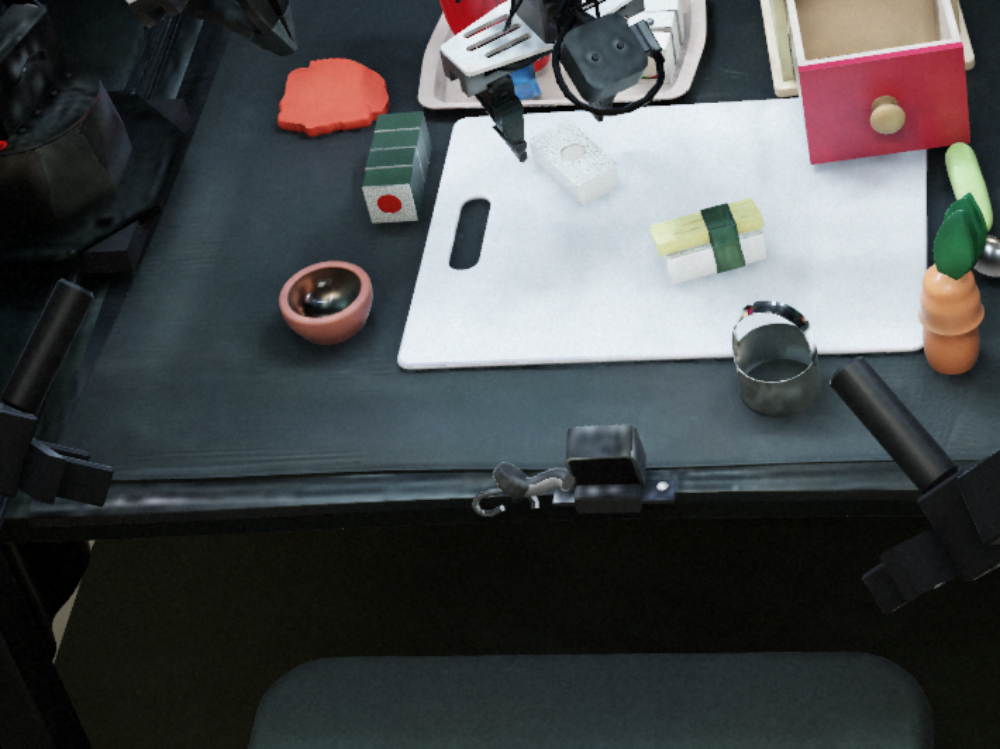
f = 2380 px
Please give distance of the small silver container near 772,396 from the white block near 555,149. Answer: Approx. 0.31 m
Please give distance of the small reddish brown bowl near 320,314 from the pink tray near 690,54. Answer: Approx. 0.38 m
Please give distance of the wooden box near 859,87 from the orange carrot near 938,316. Answer: Approx. 0.22 m
